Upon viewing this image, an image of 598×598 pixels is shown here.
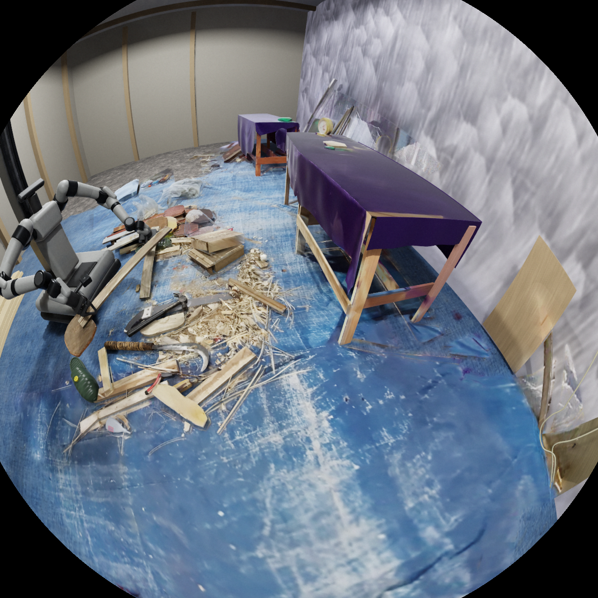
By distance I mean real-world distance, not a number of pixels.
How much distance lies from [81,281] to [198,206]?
4.564 feet

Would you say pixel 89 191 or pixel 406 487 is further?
pixel 89 191

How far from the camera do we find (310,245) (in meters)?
1.093

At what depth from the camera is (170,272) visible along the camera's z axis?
1.228 m

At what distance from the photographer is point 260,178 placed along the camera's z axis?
2.241 metres

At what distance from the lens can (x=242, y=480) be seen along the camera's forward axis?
61.2cm

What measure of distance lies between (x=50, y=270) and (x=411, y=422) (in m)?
1.986

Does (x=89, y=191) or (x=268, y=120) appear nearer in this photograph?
(x=89, y=191)

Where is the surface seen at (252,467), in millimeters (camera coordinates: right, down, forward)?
(-160, 576, 646)

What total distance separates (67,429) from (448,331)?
6.454 ft

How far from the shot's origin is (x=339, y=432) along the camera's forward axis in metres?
0.755

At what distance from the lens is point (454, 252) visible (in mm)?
786

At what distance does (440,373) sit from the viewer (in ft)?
3.047

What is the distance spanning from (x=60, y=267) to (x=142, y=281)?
516 millimetres

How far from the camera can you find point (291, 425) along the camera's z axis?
30.09 inches

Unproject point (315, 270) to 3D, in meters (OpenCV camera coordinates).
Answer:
(0.094, -0.163, 1.318)

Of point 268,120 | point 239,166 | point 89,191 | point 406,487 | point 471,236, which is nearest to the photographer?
point 406,487
